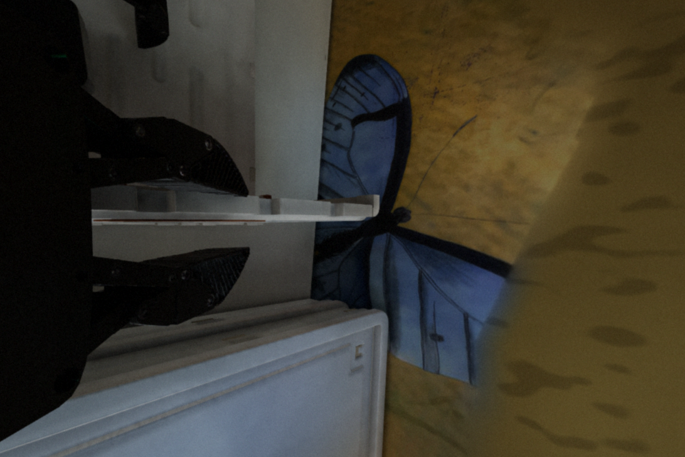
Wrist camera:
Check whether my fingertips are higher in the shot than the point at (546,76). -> no
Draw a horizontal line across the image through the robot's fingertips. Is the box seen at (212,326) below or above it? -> below
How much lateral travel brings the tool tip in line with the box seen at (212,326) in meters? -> left by 0.104
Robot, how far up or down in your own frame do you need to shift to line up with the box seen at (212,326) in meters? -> down by 0.130
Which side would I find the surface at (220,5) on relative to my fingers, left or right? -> left
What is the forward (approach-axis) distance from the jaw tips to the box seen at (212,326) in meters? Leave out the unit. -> 0.159
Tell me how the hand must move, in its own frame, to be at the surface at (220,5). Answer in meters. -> left by 0.123, up by 0.312 and forward by 0.225
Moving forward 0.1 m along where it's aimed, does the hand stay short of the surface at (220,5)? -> yes
